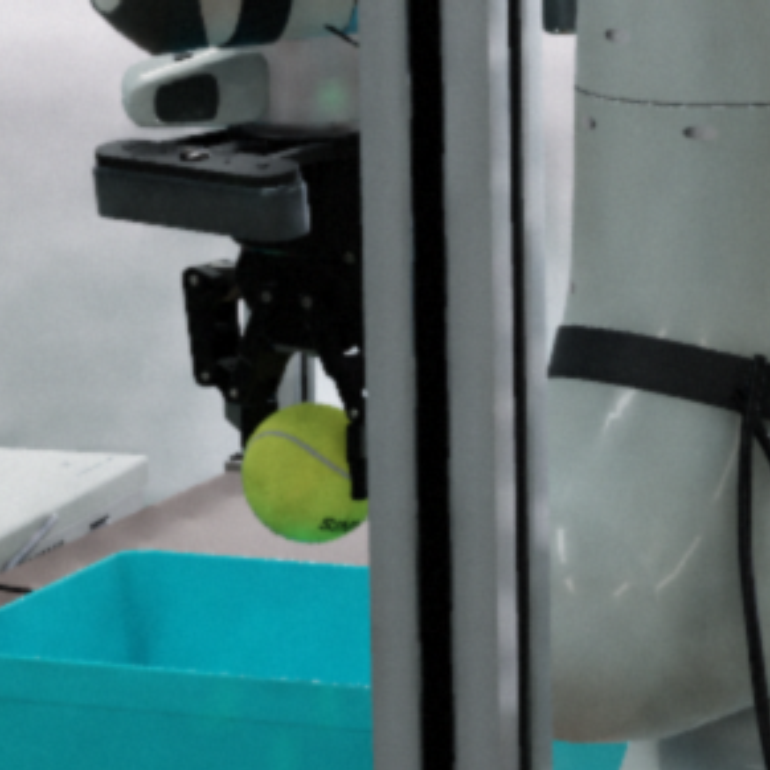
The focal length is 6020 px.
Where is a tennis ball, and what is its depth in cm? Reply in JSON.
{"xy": [284, 482], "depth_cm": 287.3}
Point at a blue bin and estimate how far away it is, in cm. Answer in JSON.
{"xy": [43, 694], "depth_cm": 288.6}
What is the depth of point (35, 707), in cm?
289.0
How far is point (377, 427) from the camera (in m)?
1.671
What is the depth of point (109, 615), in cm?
309.4
